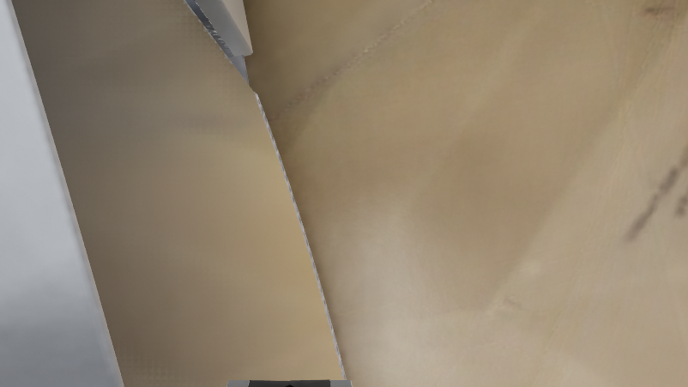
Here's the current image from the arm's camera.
Checking: how far is pixel [545, 25] from my camera right now? -> 0.769 m
Pixel [218, 301] to pixel [215, 205], how far? -> 0.060 m
Say the depth of pixel [684, 202]. -> 0.758 m
